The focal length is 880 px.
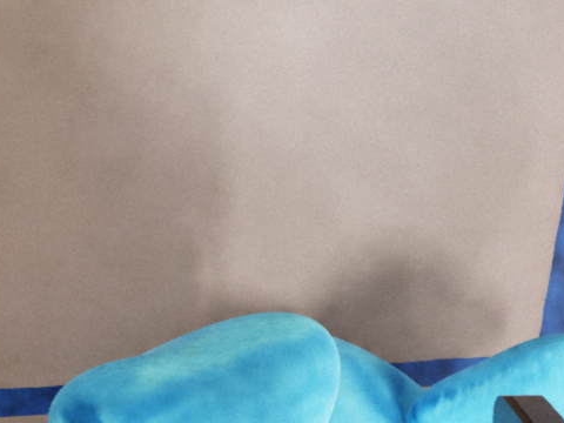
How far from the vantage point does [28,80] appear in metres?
0.23

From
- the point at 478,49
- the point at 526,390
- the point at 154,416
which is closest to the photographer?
the point at 154,416

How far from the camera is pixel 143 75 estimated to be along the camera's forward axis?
23.0cm

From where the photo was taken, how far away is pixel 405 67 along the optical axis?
0.24 meters

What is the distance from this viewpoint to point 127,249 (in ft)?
0.81

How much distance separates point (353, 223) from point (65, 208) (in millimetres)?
82

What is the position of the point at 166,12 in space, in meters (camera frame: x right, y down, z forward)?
(-0.030, -0.051, 0.225)

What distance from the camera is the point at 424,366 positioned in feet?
0.92

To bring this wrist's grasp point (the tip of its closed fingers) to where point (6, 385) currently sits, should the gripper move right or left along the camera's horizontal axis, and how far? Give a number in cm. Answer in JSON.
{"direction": "left", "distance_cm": 7.3}

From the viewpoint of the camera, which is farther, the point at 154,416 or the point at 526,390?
the point at 526,390

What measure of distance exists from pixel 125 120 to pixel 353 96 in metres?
0.06

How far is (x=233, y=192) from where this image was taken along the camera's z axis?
247 mm

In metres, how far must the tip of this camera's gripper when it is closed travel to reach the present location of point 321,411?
0.02

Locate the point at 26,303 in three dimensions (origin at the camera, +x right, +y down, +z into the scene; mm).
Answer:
(-73, 26, 248)

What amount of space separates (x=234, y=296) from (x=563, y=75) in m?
0.11

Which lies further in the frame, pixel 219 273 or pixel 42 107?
pixel 219 273

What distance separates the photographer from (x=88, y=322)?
25.4 centimetres

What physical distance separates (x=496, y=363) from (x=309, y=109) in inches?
3.34

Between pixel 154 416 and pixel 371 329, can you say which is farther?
pixel 371 329

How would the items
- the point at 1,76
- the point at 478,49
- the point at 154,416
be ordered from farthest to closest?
the point at 478,49
the point at 1,76
the point at 154,416

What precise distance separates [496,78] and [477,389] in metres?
0.09

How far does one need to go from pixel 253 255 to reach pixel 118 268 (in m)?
0.04

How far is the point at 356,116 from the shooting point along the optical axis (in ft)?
0.80

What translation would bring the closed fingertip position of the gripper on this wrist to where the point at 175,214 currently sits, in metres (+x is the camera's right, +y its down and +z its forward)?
(-0.022, -0.038, 0.096)

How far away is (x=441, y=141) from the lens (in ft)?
0.83

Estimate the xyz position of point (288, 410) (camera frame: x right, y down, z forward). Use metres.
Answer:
(0.001, 0.036, 0.158)
